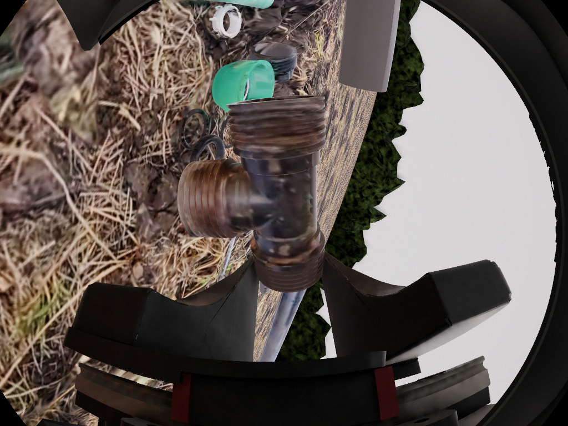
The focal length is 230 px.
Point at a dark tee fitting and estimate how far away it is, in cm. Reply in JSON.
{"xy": [268, 191], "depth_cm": 10.0}
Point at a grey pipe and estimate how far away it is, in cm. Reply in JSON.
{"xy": [367, 73], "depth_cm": 8.8}
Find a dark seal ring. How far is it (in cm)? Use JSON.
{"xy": [206, 138], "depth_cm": 21.9}
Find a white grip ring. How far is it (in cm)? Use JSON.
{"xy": [232, 31], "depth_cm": 17.6}
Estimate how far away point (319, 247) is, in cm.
12.4
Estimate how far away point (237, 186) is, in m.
0.10
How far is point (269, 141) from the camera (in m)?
0.08
